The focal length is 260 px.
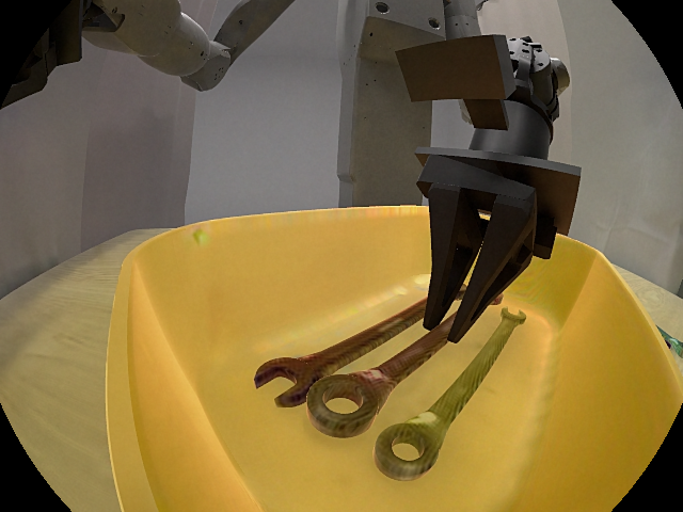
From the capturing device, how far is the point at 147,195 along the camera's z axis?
1.525 ft

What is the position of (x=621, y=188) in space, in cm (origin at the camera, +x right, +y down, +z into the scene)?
(69.3, -16.8, 34.1)

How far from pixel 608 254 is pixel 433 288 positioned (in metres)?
0.68

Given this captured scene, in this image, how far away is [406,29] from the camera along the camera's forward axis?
1.199ft

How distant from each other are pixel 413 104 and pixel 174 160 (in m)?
0.63

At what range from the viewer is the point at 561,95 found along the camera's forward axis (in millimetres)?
457

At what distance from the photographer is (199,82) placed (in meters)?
0.40

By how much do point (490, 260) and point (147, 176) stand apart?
25.07 inches

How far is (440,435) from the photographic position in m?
0.07

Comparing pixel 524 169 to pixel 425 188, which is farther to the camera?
pixel 425 188

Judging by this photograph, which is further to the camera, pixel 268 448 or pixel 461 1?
pixel 461 1

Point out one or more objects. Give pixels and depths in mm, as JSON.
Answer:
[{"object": "olive-yellow wrench", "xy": [432, 437], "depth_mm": 70}, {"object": "reddish-brown wrench", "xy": [349, 351], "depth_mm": 121}]

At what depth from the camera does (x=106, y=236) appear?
12.77 inches

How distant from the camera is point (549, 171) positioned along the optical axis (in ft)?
0.30

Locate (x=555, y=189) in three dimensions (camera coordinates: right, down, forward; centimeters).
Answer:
(11.4, -3.6, 10.0)

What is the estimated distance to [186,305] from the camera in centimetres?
9.1

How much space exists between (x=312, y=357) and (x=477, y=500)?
0.10 m

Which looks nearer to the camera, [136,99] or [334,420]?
[334,420]
